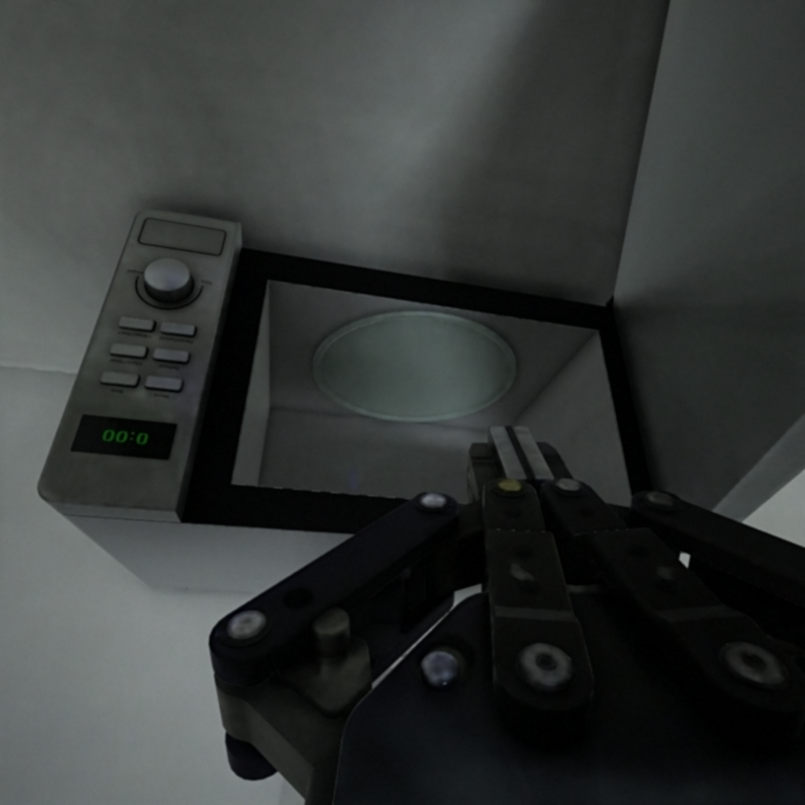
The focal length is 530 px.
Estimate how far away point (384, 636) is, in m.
0.108
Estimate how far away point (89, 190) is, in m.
0.418
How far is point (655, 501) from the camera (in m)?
0.113
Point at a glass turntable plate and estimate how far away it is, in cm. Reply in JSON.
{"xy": [394, 362], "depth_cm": 53.4}
